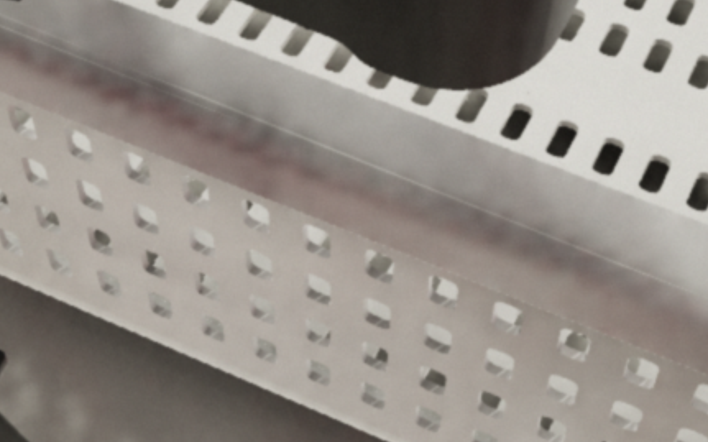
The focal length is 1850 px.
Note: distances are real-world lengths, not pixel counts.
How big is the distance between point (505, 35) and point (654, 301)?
67mm

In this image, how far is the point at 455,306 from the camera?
256 millimetres

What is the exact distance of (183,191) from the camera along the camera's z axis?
10.37 inches

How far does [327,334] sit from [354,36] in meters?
0.189

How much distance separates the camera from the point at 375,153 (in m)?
0.216

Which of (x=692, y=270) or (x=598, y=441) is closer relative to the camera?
(x=692, y=270)

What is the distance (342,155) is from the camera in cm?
21.6

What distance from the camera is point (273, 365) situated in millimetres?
301

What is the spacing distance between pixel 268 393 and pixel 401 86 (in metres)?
0.074

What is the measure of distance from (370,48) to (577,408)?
0.404 ft

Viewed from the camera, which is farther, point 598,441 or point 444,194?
point 598,441

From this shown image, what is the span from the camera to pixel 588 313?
0.212 m

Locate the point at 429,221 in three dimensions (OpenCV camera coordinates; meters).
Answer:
(0.009, 0.000, 0.213)

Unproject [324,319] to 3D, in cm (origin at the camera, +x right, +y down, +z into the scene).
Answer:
(-0.4, 1.5, 27.8)

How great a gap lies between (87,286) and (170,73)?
9.4 cm

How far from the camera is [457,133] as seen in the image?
219 millimetres

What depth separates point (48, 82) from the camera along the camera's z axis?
0.736ft

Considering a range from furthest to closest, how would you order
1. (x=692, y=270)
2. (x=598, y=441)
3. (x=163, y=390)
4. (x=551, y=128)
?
(x=551, y=128) → (x=163, y=390) → (x=598, y=441) → (x=692, y=270)

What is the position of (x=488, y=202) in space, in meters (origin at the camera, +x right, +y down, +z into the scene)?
(0.015, -0.002, 0.212)

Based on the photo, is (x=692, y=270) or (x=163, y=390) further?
(x=163, y=390)

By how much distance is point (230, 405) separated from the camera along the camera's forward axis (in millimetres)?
325

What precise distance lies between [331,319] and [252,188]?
59 mm

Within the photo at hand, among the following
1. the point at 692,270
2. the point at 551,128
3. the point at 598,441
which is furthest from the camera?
the point at 551,128
